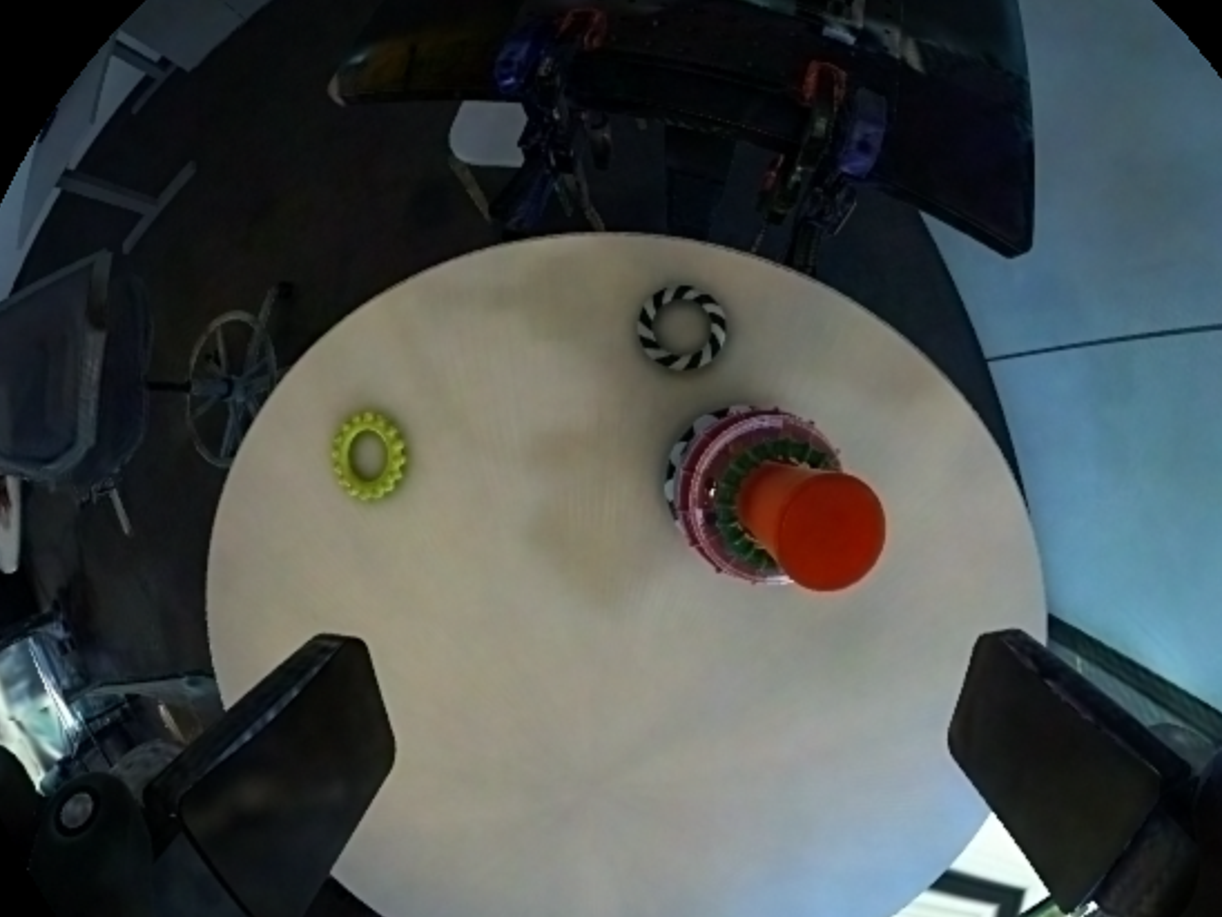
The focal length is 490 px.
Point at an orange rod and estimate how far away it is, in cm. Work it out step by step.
Location: (799, 525)
Endpoints: (773, 557), (853, 477)
Size in pixels = √((853 - 773)² + (557 - 477)²) = 113 px
Actual size ≈ 3.7 cm
Depth = focal length × actual size / size in pixels = 490 × 3.7 / 113 = 16.0 cm
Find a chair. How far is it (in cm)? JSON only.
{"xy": [105, 369], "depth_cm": 63.8}
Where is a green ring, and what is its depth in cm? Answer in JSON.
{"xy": [757, 454], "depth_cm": 21.2}
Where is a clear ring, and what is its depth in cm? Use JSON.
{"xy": [721, 454], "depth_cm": 22.3}
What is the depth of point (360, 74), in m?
0.26
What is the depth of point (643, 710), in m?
0.38
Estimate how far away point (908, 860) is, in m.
0.41
